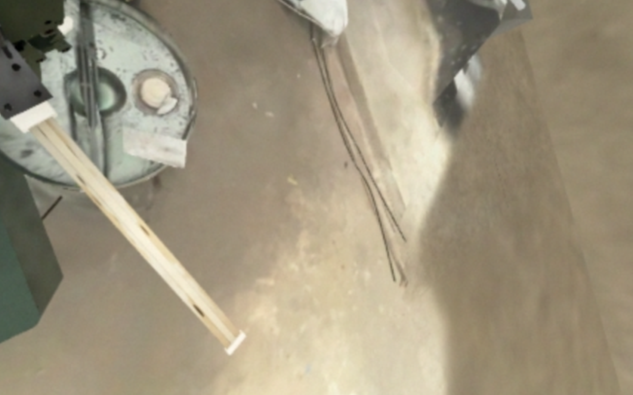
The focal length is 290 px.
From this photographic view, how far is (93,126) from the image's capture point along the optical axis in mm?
310

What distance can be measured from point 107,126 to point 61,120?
0.05m

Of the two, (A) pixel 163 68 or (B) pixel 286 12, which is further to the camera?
(B) pixel 286 12

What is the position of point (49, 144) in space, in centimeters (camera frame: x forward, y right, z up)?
(21.9, -24.6, 4.9)

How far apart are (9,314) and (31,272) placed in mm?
57

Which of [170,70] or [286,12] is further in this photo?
[286,12]

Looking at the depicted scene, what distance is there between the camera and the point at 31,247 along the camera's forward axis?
0.38 m

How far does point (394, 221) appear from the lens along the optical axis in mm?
1299

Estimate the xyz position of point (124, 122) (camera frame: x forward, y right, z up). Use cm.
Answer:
(36.0, -27.8, 11.0)

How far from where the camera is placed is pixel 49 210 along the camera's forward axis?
0.54 metres

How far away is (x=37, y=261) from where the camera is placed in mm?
385

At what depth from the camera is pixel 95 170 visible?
243mm

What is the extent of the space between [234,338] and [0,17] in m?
0.34

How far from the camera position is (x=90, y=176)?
24.0 cm

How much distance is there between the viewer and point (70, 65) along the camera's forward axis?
316 millimetres

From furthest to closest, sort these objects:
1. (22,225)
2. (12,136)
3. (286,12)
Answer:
(286,12)
(22,225)
(12,136)

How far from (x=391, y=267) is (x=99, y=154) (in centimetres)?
114.3

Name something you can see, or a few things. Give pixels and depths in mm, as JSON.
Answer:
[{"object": "grey flat plate", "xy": [176, 154], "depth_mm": 384}, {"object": "white crumpled bag", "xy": [317, 12], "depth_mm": 933}]
